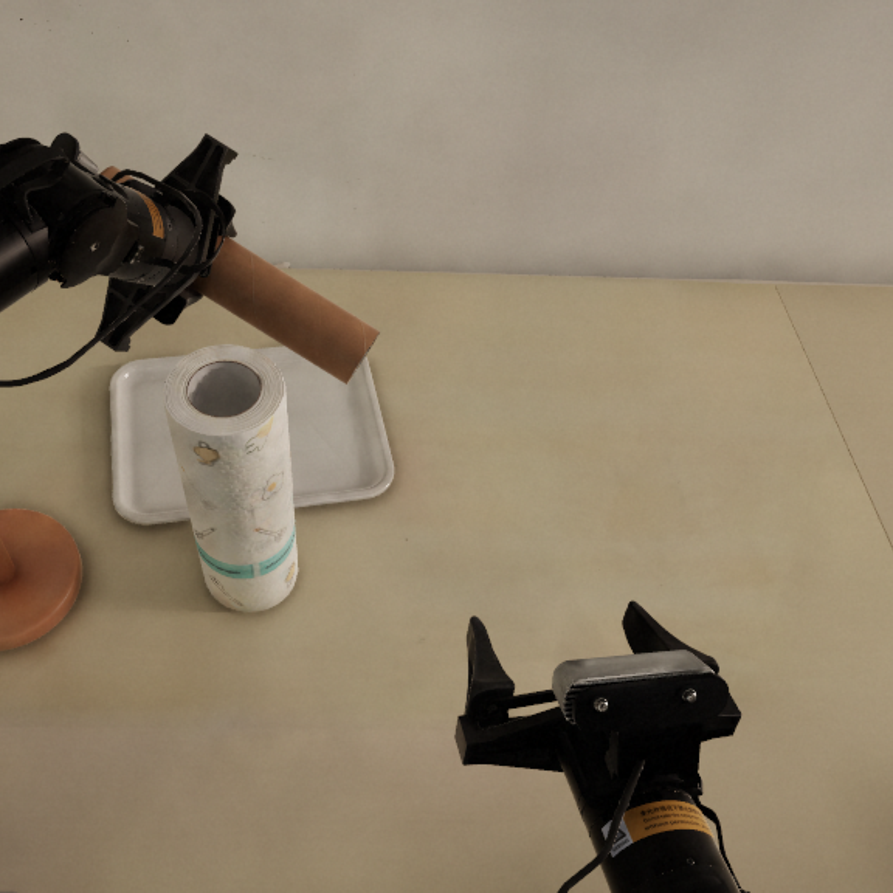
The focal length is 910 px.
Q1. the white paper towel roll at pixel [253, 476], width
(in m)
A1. 0.079 meters

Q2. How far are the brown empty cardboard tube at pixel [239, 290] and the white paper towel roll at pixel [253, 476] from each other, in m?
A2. 0.158 meters

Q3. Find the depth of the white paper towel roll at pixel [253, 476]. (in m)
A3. 0.627 meters

